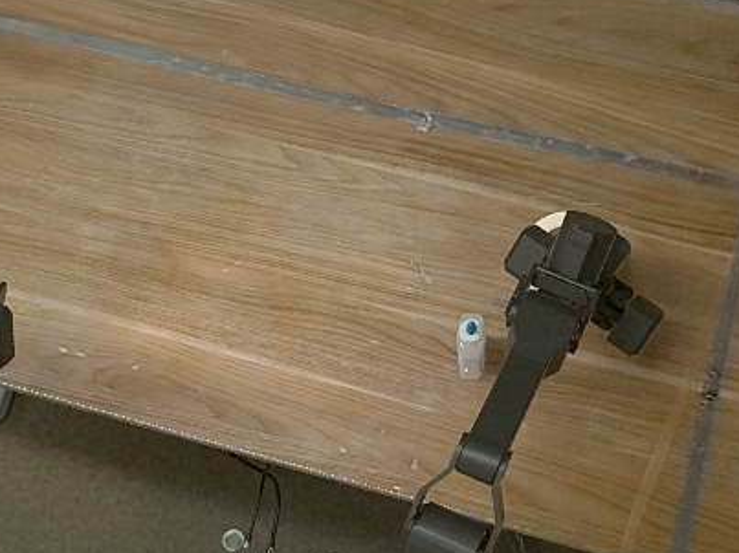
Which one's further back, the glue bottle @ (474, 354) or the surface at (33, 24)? the surface at (33, 24)
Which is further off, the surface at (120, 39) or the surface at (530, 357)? the surface at (120, 39)
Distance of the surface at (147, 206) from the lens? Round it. roughly 1.6m
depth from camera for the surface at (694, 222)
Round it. roughly 1.5m
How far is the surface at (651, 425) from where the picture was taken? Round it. roughly 1.5m
